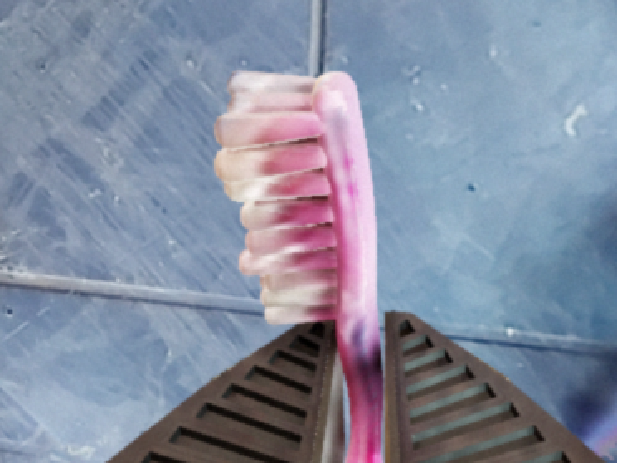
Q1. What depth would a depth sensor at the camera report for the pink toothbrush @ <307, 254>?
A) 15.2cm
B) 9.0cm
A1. B)

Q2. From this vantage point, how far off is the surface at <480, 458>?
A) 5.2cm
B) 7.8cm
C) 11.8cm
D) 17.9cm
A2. B)

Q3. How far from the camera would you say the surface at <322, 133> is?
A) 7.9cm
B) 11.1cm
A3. A)

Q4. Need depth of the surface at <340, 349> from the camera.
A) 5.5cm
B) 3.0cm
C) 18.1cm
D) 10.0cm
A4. D)

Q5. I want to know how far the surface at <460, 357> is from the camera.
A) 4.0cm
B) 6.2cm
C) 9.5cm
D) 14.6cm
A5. C)

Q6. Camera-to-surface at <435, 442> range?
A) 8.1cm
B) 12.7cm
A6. A)

